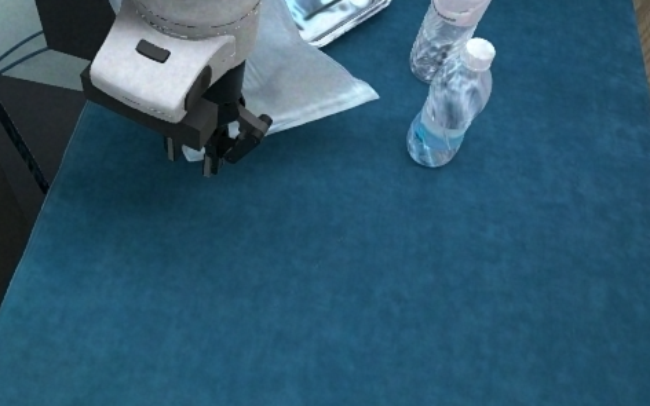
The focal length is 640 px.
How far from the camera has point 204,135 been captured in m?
0.44

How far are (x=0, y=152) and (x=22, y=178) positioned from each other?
0.08 meters

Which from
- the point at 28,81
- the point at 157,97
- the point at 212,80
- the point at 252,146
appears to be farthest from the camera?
the point at 28,81

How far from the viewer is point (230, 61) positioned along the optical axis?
43.8cm

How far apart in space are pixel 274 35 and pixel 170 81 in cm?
29.1

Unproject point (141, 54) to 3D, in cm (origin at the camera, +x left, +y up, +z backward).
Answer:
(11.7, 9.5, -41.0)

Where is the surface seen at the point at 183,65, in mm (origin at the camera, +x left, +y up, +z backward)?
(90, 87, -409)

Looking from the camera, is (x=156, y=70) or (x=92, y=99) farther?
(x=92, y=99)

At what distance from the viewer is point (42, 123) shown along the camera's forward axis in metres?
1.41

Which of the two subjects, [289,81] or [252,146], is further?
[289,81]

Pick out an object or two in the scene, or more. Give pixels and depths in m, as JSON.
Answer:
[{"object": "clear bottle", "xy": [446, 36], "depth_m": 0.758}]

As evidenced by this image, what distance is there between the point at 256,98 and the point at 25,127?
0.97 m

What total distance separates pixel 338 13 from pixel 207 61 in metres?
0.49

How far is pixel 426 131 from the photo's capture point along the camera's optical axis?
71.7 centimetres

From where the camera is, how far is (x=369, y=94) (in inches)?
26.54

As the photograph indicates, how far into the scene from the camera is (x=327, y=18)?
86.0 cm

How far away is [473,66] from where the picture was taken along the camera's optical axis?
2.078ft

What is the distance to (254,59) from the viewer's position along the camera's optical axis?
65.1 centimetres
